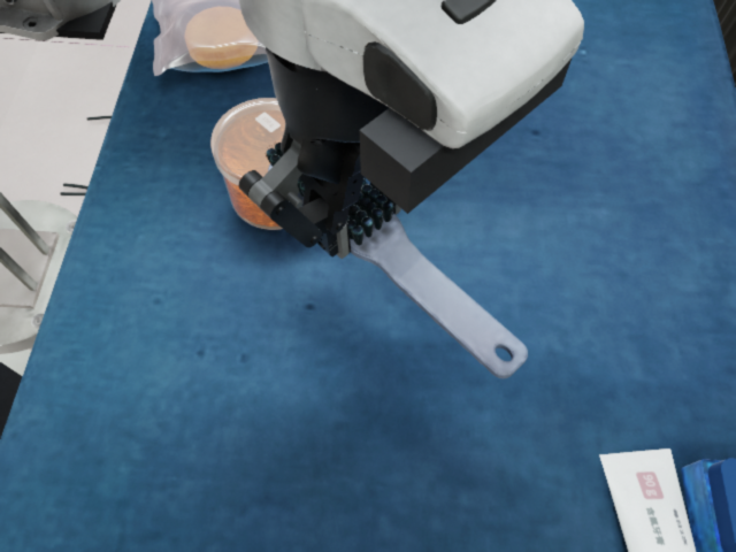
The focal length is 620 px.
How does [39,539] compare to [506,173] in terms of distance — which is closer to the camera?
[39,539]

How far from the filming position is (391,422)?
456mm

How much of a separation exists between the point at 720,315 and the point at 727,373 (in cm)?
4.9

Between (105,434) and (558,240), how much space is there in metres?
0.392

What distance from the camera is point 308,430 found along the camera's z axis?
0.452 metres

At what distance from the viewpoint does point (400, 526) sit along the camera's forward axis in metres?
0.423

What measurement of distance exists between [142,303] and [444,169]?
13.81 inches

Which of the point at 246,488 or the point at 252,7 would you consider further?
the point at 246,488

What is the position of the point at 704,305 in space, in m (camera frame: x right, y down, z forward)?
(0.274, 0.024, 0.504)

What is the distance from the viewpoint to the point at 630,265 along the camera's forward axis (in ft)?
1.707

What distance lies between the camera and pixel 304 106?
25.6 cm

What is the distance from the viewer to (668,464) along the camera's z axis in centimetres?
44.2

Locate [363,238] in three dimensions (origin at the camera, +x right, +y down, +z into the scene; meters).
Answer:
(-0.003, -0.023, 0.385)

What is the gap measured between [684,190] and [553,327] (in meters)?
0.192

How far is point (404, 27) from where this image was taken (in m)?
0.191

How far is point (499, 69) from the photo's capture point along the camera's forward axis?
0.193 metres

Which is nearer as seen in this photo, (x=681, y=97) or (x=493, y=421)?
(x=493, y=421)

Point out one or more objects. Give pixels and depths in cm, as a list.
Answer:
- white toothpaste tube [651, 508]: 42.0 cm
